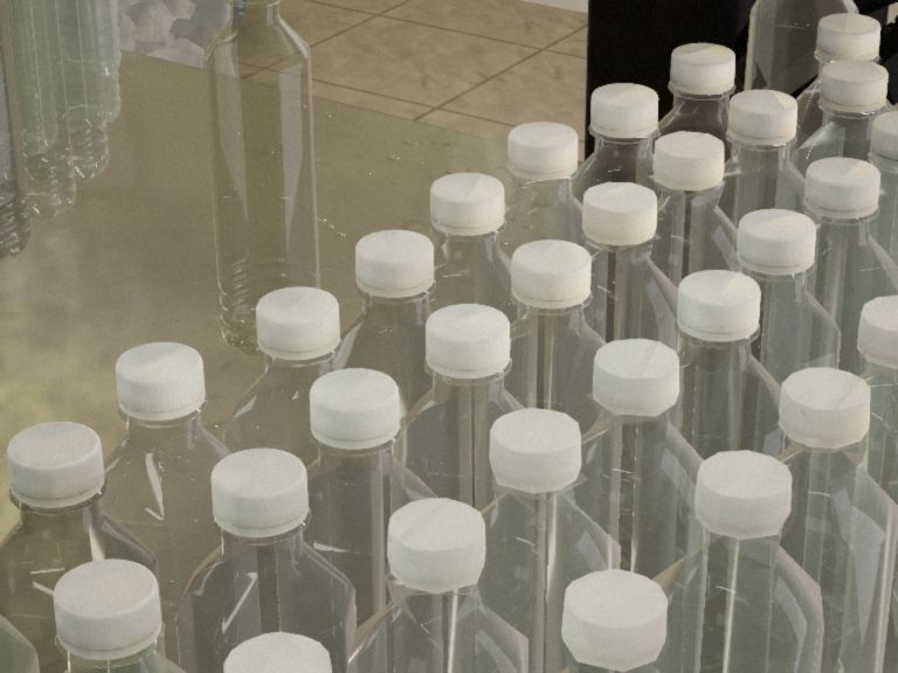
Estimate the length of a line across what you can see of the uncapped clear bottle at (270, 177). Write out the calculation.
Physical size ≈ 5.5 cm
Edge pixels: (211, 180), (314, 175)
Size in the image = √((314 - 211)² + (180 - 175)²) = 103 px
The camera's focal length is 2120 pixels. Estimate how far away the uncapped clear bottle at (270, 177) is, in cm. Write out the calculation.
Distance = focal length · physical size / size in the image = 2120 · 5.5 / 103 = 113.2 cm
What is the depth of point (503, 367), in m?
0.741
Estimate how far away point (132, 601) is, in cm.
59.3
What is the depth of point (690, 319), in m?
0.760
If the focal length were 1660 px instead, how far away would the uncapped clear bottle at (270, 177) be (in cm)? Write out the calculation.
Distance = focal length · physical size / size in the image = 1660 · 5.5 / 103 = 88.6 cm
